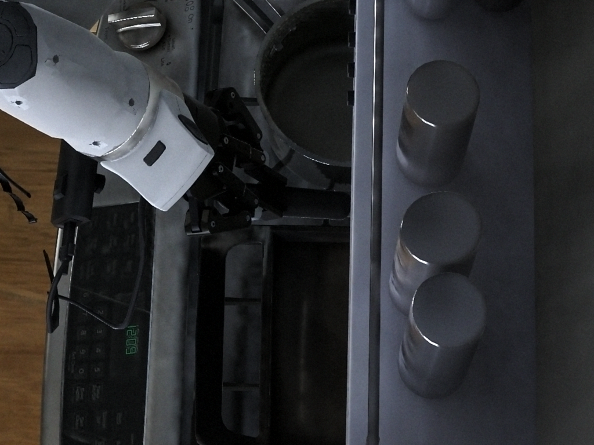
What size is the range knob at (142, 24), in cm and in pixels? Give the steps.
Actual size ≈ 5.2 cm
Edges: (118, 35), (164, 15)
Size in the image = √((164 − 118)² + (35 − 15)²) = 50 px
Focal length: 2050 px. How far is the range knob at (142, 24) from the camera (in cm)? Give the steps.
Distance = focal length × actual size / size in the image = 2050 × 5.2 / 50 = 213.2 cm
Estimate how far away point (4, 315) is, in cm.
290.9
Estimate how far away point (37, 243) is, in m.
2.944
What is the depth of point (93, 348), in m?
1.951
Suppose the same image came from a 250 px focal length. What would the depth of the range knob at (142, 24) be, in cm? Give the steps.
Distance = focal length × actual size / size in the image = 250 × 5.2 / 50 = 26.0 cm
